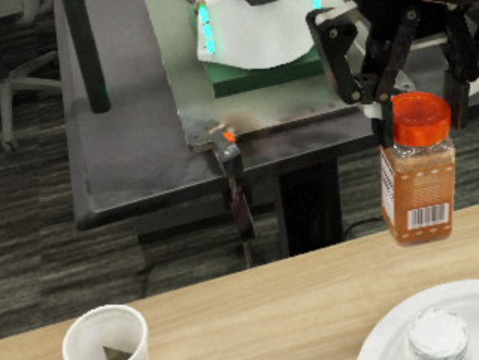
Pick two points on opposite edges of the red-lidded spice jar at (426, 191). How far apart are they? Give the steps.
Actual span ≈ 5.4 cm
Opposite edges: (380, 191), (453, 191)
Apparent span = 453 - 380 = 73 px
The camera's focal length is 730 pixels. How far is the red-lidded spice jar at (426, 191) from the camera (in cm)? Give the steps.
Distance = focal length * actual span / apparent span = 730 * 5.4 / 73 = 54.0 cm
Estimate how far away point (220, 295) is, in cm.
63.9
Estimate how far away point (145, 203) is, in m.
0.839
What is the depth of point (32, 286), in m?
2.119
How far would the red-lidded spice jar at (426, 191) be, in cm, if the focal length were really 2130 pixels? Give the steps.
Distance = focal length * actual span / apparent span = 2130 * 5.4 / 73 = 157.6 cm
